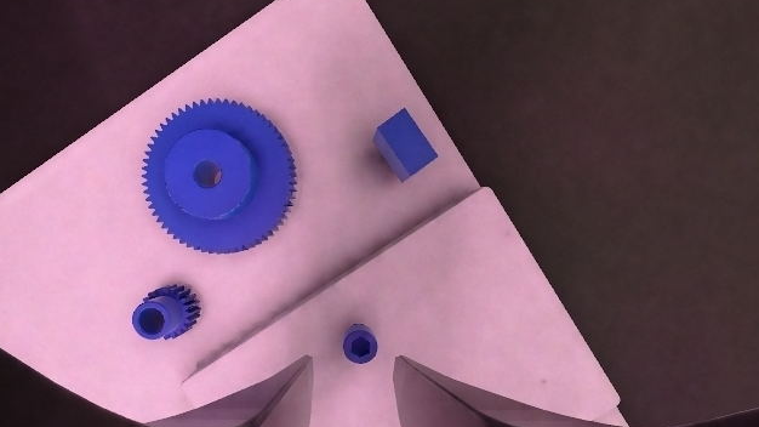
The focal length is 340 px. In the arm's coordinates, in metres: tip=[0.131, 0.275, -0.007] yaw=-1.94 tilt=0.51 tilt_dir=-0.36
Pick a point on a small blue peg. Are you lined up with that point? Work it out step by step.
Small blue peg: at (364, 340)
Spot straight below the gripper: (352, 357)
Error right in the picture ≈ 0.005 m
Error up in the picture ≈ 0.005 m
Picture right, in the arm's axes = (cos(yaw), sin(yaw)) = (cos(-1.94), sin(-1.94)) = (-0.361, -0.933)
Picture up, in the arm's axes = (-sin(yaw), cos(yaw)) = (0.933, -0.361)
Move = error right × picture right + error up × picture up = 0.005 × (-0.361, -0.933) + 0.005 × (0.933, -0.361) = (0.003, -0.006) m
New position = tip + move = (0.131, 0.275) + (0.003, -0.006) = (0.134, 0.269) m
Distance to move = √(0.003² + (-0.006)²) = 0.007 m
Lined up (within 0.02 m)? 0.007 < 0.02, so yes
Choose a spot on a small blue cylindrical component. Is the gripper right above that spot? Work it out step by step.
Small blue cylindrical component: at (172, 320)
Spot straight below the gripper: (352, 357)
Error right in the picture ≈ -0.070 m
Error up in the picture ≈ 0.012 m
Picture right, in the arm's axes = (cos(yaw), sin(yaw)) = (cos(-1.94), sin(-1.94)) = (-0.361, -0.933)
Picture up, in the arm's axes = (-sin(yaw), cos(yaw)) = (0.933, -0.361)
Move = error right × picture right + error up × picture up = -0.070 × (-0.361, -0.933) + 0.012 × (0.933, -0.361) = (0.036, 0.061) m
New position = tip + move = (0.131, 0.275) + (0.036, 0.061) = (0.167, 0.336) m
Distance to move = √(0.036² + 0.061²) = 0.071 m
Lined up (within 0.02 m)? 0.071 ≥ 0.02, so no
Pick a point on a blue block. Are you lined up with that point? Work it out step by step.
Blue block: at (412, 146)
Spot straight below the gripper: (352, 357)
Error right in the picture ≈ 0.021 m
Error up in the picture ≈ 0.076 m
Picture right, in the arm's axes = (cos(yaw), sin(yaw)) = (cos(-1.94), sin(-1.94)) = (-0.361, -0.933)
Picture up, in the arm's axes = (-sin(yaw), cos(yaw)) = (0.933, -0.361)
Move = error right × picture right + error up × picture up = 0.021 × (-0.361, -0.933) + 0.076 × (0.933, -0.361) = (0.063, -0.047) m
New position = tip + move = (0.131, 0.275) + (0.063, -0.047) = (0.194, 0.228) m
Distance to move = √(0.063² + (-0.047)²) = 0.079 m
Lined up (within 0.02 m)? 0.079 ≥ 0.02, so no
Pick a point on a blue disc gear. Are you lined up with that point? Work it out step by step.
Blue disc gear: at (258, 208)
Spot straight below the gripper: (352, 357)
Error right in the picture ≈ -0.038 m
Error up in the picture ≈ 0.056 m
Picture right, in the arm's axes = (cos(yaw), sin(yaw)) = (cos(-1.94), sin(-1.94)) = (-0.361, -0.933)
Picture up, in the arm's axes = (-sin(yaw), cos(yaw)) = (0.933, -0.361)
Move = error right × picture right + error up × picture up = -0.038 × (-0.361, -0.933) + 0.056 × (0.933, -0.361) = (0.066, 0.015) m
New position = tip + move = (0.131, 0.275) + (0.066, 0.015) = (0.197, 0.290) m
Distance to move = √(0.066² + 0.015²) = 0.068 m
Lined up (within 0.02 m)? 0.068 ≥ 0.02, so no
